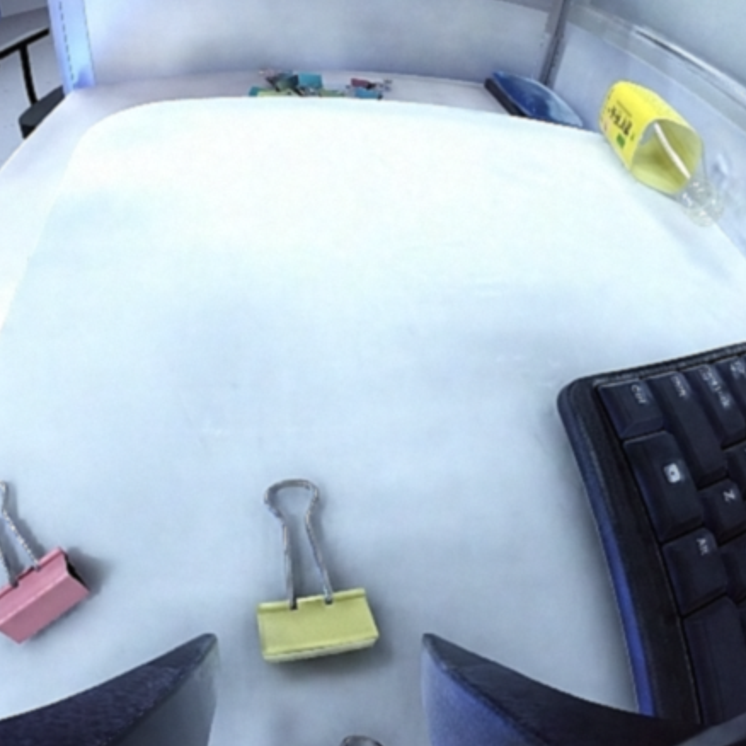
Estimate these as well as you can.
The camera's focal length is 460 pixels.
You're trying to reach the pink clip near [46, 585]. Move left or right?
Left.
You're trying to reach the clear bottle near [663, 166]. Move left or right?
Right.
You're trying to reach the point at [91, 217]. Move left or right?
Left.
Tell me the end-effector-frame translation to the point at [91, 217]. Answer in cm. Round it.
Left 11cm, up 13cm and forward 11cm.
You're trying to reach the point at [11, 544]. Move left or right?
Left.
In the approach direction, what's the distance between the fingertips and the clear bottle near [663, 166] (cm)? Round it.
~14cm.
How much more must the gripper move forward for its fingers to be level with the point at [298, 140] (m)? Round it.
~0.16m.
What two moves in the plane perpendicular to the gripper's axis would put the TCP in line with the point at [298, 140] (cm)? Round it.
Left 1cm and up 20cm.
